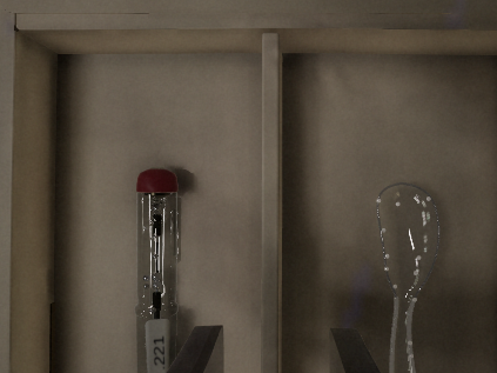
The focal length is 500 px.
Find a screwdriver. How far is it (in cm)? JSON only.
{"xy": [156, 240], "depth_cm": 17.1}
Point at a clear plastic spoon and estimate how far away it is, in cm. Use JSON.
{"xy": [408, 251], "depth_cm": 18.5}
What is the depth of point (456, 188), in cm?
18.8
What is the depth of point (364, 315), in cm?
18.7
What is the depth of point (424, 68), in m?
0.19
